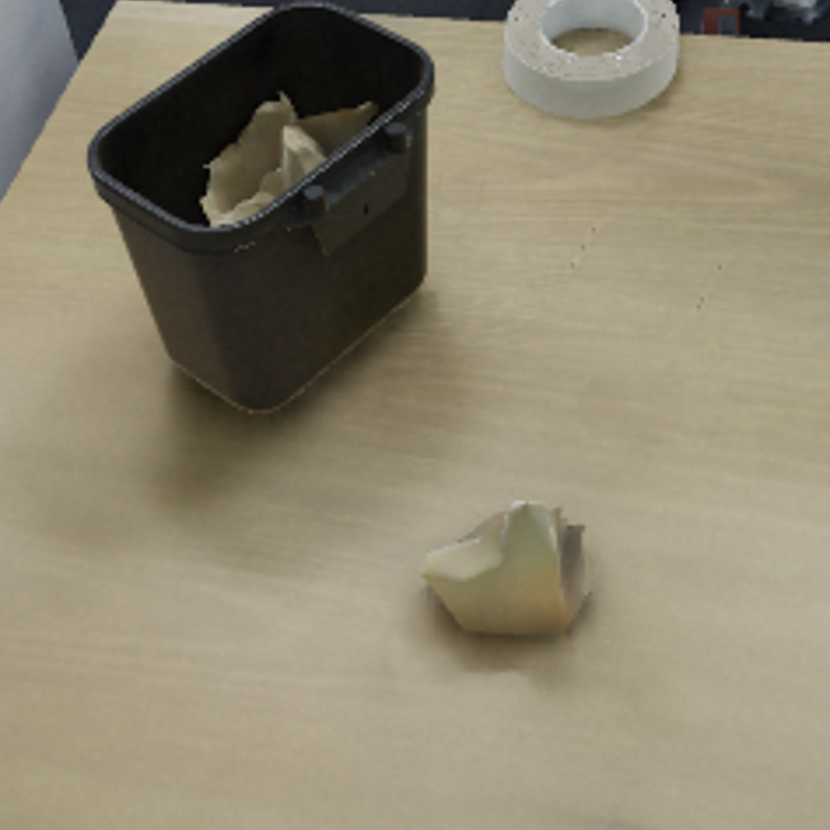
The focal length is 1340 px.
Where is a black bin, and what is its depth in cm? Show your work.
Position in the image: (334, 267)
Edge pixels: (147, 297), (434, 96)
Size in pixels = sqrt((434 - 147)^2 + (297 - 96)^2) = 350 px
True size: about 19.9 cm
Depth = focal length * true size / size in pixels = 1340 * 19.9 / 350 = 76.2 cm
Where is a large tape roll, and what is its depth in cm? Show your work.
Position in the image: (569, 96)
Edge pixels: (505, 45), (679, 45)
Size in pixels = 679 - 505 = 174 px
True size: about 12.3 cm
Depth = focal length * true size / size in pixels = 1340 * 12.3 / 174 = 94.7 cm
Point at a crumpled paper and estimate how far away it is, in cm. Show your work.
Position in the image: (551, 583)
Edge pixels: (455, 618), (581, 540)
Size in pixels = sqrt((581 - 455)^2 + (618 - 540)^2) = 148 px
True size: about 7.9 cm
Depth = focal length * true size / size in pixels = 1340 * 7.9 / 148 = 71.5 cm
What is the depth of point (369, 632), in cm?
73.8
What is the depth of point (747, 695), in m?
0.691
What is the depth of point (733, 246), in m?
0.871
